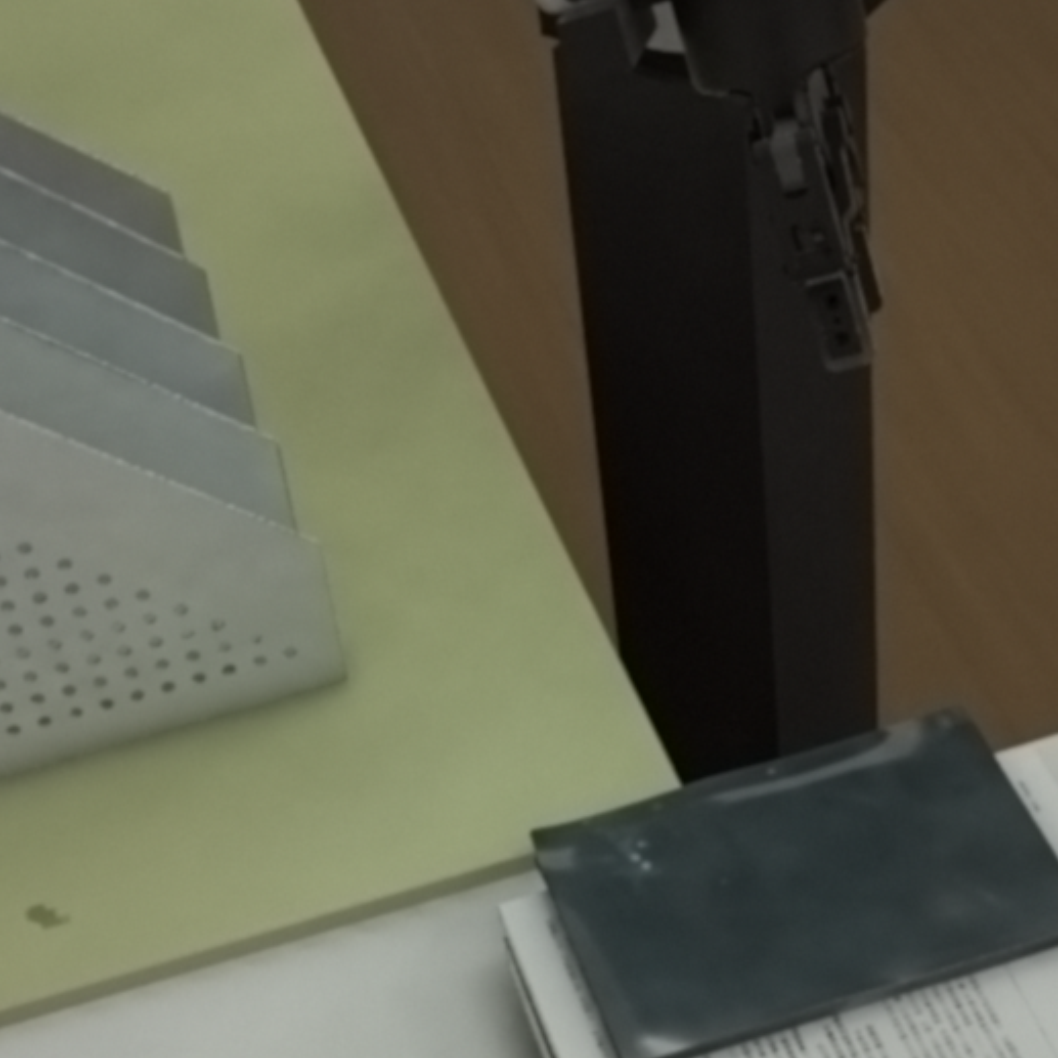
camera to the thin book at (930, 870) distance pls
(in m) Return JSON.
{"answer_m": 1.183}
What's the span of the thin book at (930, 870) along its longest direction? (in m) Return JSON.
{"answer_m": 0.211}
